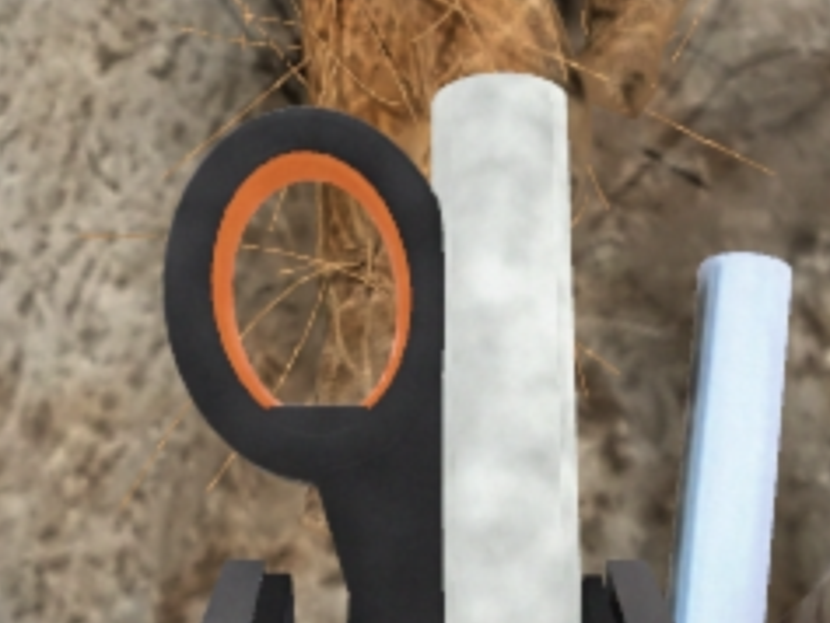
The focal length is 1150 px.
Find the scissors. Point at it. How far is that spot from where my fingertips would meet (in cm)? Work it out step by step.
Where the fingertips would meet: at (435, 619), depth ~ 12.2 cm
Scissors: at (429, 565), depth ~ 11.8 cm
Ahead = object depth - fingertip depth = 11.8 - 12.2 = -0.4 cm
Right of the fingertips ~ -0.1 cm
Down from the fingertips ~ -0.6 cm
Total distance = sqrt(ahead**2 + right**2 + down**2) = sqrt((-0.4)**2 + (-0.1)**2 + (-0.6)**2) = 0.7 cm
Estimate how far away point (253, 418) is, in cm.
12.2
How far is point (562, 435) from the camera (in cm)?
12.0
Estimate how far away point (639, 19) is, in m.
0.249
